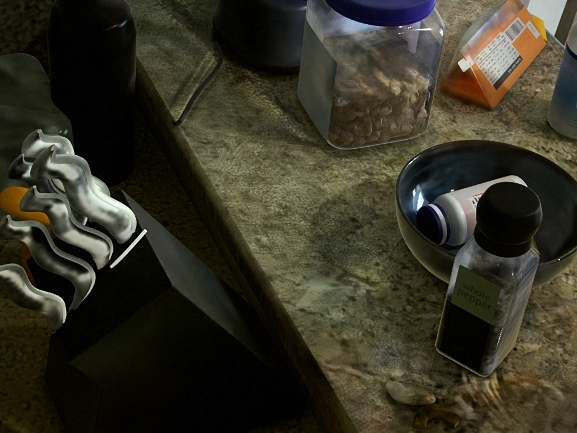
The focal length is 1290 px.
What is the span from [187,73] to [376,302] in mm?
392

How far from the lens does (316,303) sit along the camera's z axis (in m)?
1.173

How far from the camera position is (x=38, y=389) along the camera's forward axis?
3.994 feet

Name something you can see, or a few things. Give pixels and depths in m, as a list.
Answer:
- pepper bottle (478,331): 1.091 m
- knife (77,171): 0.996 m

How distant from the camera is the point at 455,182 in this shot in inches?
50.38

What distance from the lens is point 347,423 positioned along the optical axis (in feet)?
3.513

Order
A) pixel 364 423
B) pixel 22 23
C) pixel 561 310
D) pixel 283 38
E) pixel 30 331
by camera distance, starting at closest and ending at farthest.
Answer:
1. pixel 364 423
2. pixel 561 310
3. pixel 30 331
4. pixel 283 38
5. pixel 22 23

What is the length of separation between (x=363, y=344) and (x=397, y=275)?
0.098m

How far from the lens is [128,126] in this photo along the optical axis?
1.408 metres

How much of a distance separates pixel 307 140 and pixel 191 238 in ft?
0.547

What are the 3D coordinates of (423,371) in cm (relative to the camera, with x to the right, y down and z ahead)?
(11.7, 13.4, 112.1)

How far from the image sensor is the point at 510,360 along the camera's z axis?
113.9 cm

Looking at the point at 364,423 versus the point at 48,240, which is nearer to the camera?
the point at 48,240

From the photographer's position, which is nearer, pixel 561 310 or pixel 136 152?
pixel 561 310

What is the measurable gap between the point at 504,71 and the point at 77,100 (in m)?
0.477

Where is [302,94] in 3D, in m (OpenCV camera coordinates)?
(0.015, -0.130, 1.380)

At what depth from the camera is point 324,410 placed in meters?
1.102

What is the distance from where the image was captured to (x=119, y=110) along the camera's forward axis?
1380 millimetres
